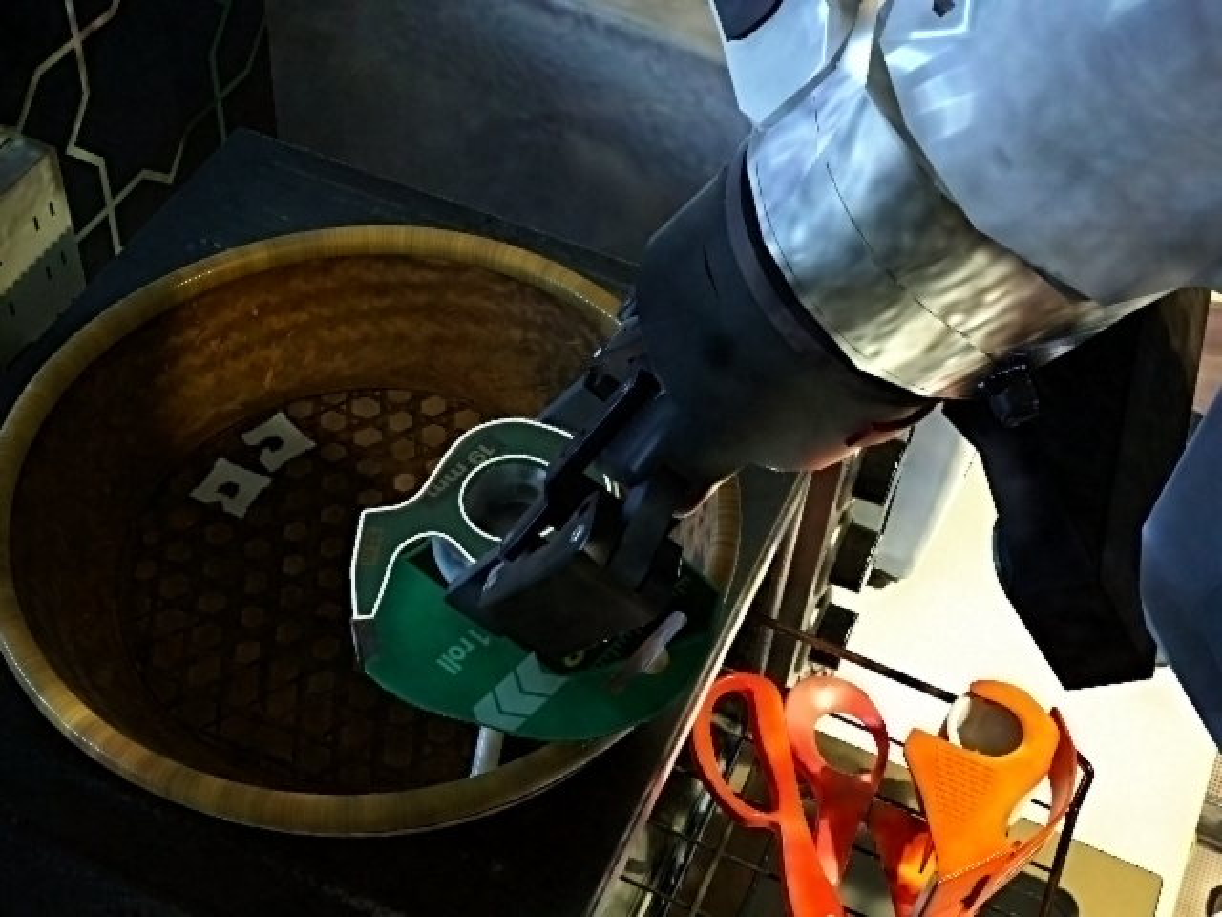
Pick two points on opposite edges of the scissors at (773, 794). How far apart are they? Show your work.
True size ≈ 6.6 cm
Opposite edges: (708, 792), (872, 799)
Size in the image = √((872 - 708)² + (799 - 792)²) = 164 px
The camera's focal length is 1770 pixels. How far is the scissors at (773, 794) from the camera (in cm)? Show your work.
Depth = focal length × true size / size in the image = 1770 × 6.6 / 164 = 71.2 cm
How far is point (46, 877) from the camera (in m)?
0.548
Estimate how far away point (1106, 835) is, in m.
0.869
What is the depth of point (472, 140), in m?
0.873
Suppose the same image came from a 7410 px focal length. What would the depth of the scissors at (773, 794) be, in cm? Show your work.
Depth = focal length × true size / size in the image = 7410 × 6.6 / 164 = 298.2 cm
